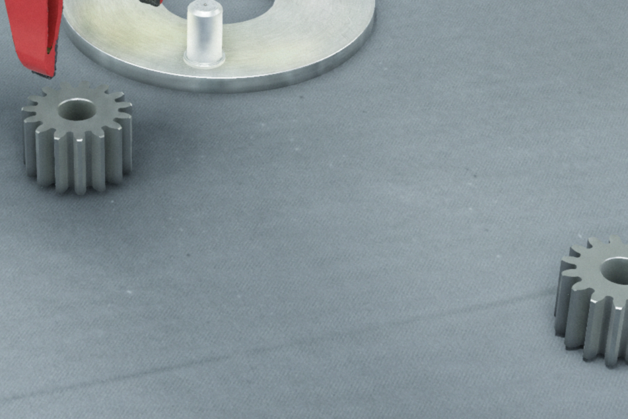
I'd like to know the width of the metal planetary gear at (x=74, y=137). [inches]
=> 1.6 inches.
